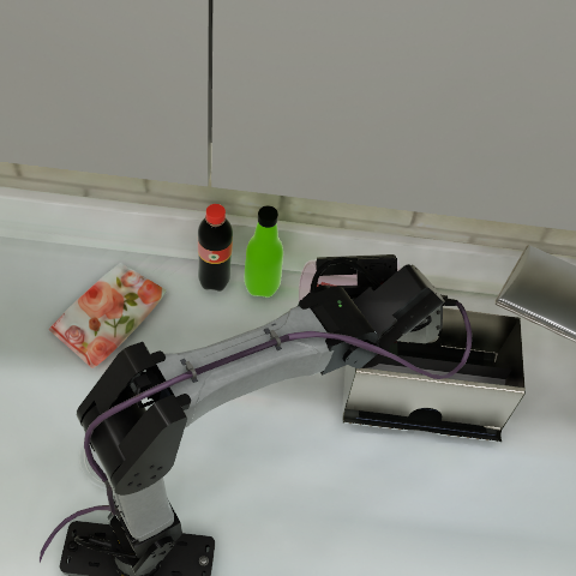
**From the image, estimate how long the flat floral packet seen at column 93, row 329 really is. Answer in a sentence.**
I'd put the flat floral packet seen at column 93, row 329 at 0.6 ft.

